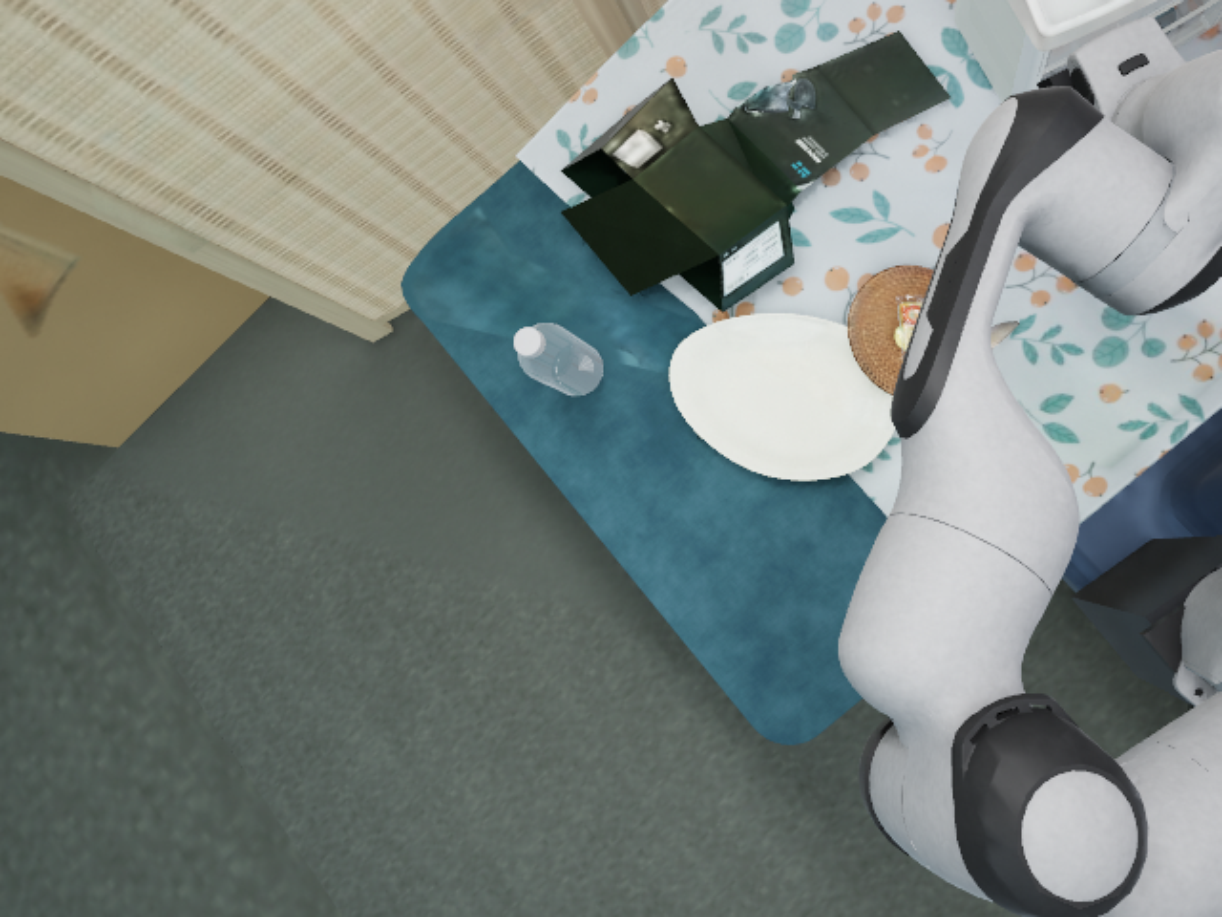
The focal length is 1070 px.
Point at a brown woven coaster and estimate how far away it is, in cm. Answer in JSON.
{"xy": [863, 321], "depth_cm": 115.7}
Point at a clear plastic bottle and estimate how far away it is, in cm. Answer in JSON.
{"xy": [573, 358], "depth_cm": 114.3}
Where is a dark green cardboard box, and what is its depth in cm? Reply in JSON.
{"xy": [732, 191], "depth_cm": 113.7}
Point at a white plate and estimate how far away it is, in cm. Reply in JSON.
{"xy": [772, 383], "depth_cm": 120.2}
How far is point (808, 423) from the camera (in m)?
1.19
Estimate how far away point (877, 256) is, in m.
1.19
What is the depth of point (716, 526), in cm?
120.7
